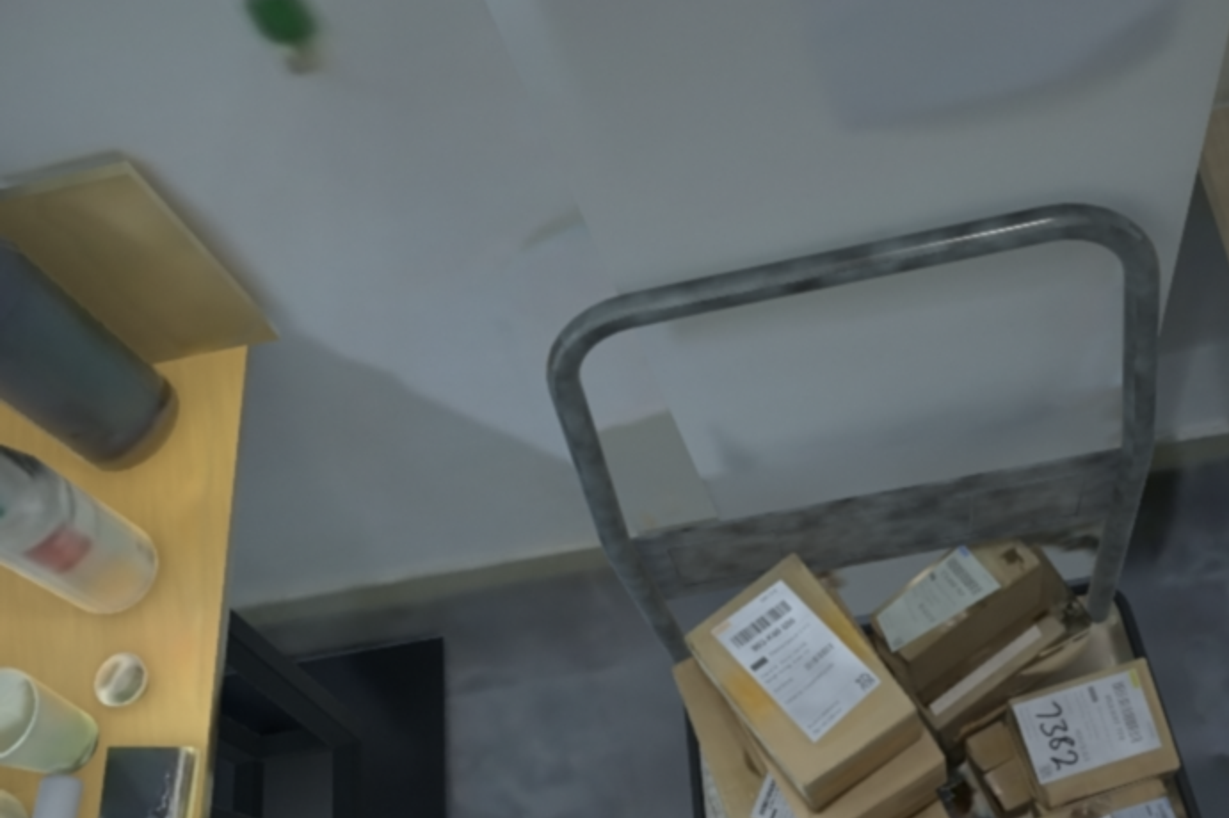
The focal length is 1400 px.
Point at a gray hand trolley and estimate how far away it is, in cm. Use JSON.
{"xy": [669, 559], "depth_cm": 130.8}
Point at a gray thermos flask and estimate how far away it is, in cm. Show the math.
Pixel: (50, 379)
Edge pixels: (16, 414), (101, 318)
Apparent size = √((101 - 16)² + (414 - 318)²) = 128 px
Actual size ≈ 10.2 cm
Distance = focal length × actual size / apparent size = 1400 × 10.2 / 128 = 111.6 cm
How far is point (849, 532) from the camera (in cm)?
129.8
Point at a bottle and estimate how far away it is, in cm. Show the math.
Pixel: (96, 539)
Edge pixels: (32, 581), (89, 494)
Apparent size = √((89 - 32)² + (581 - 494)²) = 104 px
Actual size ≈ 7.9 cm
Distance = focal length × actual size / apparent size = 1400 × 7.9 / 104 = 106.3 cm
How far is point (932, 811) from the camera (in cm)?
126.8
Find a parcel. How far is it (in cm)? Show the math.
Pixel: (835, 681)
Edge pixels: (737, 595), (873, 769)
Apparent size = √((873 - 737)² + (769 - 595)²) = 221 px
Actual size ≈ 18.3 cm
Distance = focal length × actual size / apparent size = 1400 × 18.3 / 221 = 115.9 cm
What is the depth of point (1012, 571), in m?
1.353
